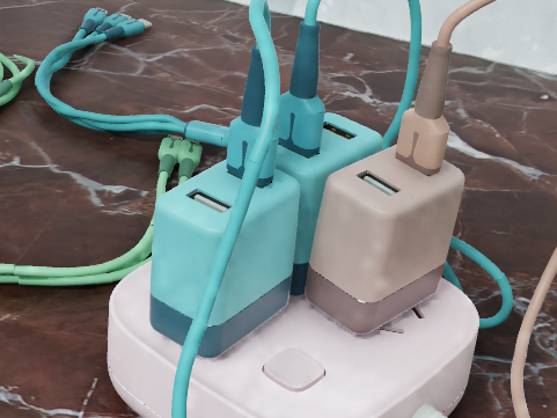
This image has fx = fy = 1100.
The camera is separated from the teal cable at column 129, row 28 by 57.9 cm.
The estimated depth of the pinkish-beige plug at column 400, row 257 from the camera is 32.1 cm.
Between the surface at column 26, row 121 and the surface at column 165, row 11, the nearer to the camera turns out to be the surface at column 26, row 121.
In camera coordinates, the surface at column 27, row 173 has a depth of 45.8 cm.
The segment joining the teal cable at column 129, row 28 and the pinkish-beige plug at column 400, row 257 has a length of 30.3 cm.
